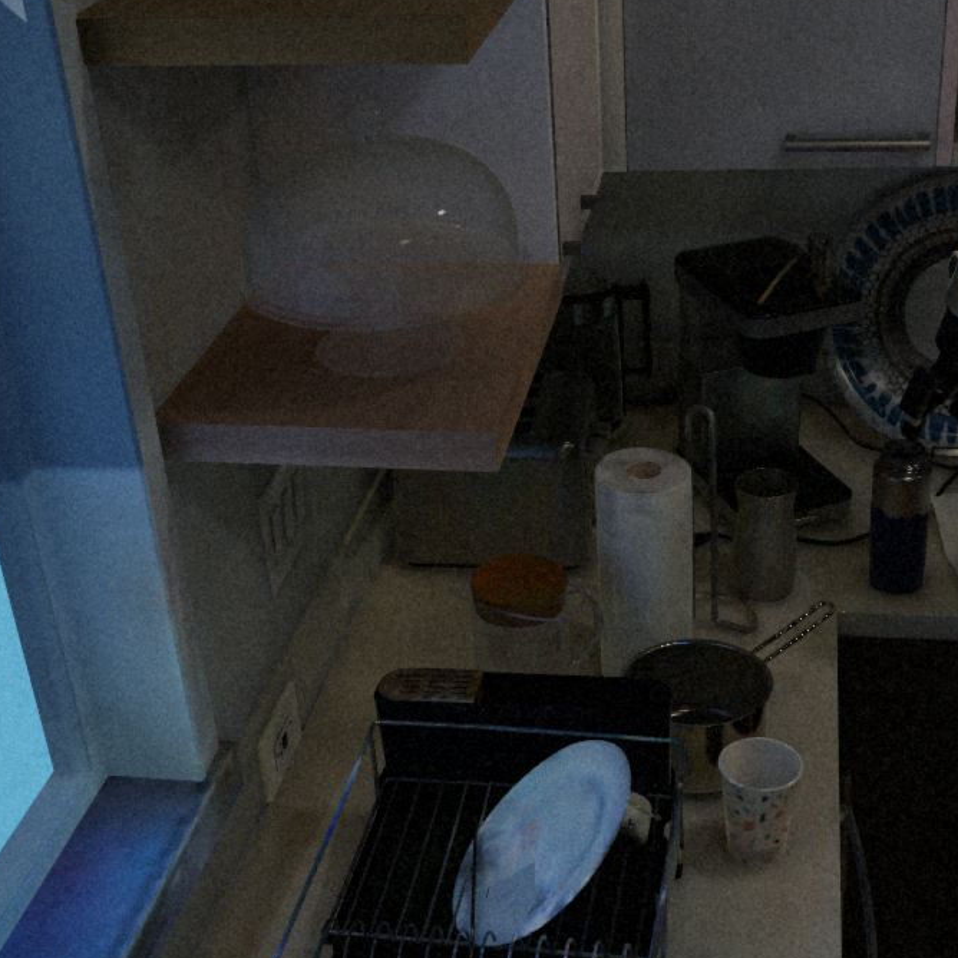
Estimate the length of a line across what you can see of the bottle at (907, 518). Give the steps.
True size ≈ 7.3 cm
Endpoints: (870, 515), (929, 520)
Size in the image = √((929 - 870)² + (520 - 515)²) = 59 px
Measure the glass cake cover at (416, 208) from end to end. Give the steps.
True size ≈ 24.2 cm
Endpoints: (247, 208), (513, 208)
Size in the image = 513 - 247 = 266 px
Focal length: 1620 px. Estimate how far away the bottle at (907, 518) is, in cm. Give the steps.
Depth = focal length × true size / size in the image = 1620 × 7.3 / 59 = 200.4 cm
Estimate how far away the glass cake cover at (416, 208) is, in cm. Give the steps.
Depth = focal length × true size / size in the image = 1620 × 24.2 / 266 = 147.4 cm
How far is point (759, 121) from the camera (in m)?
2.070
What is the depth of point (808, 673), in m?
1.985
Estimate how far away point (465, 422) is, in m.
1.429
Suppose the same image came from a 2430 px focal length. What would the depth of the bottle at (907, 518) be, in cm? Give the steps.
Depth = focal length × true size / size in the image = 2430 × 7.3 / 59 = 300.7 cm
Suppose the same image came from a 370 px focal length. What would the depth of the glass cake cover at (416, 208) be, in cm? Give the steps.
Depth = focal length × true size / size in the image = 370 × 24.2 / 266 = 33.7 cm
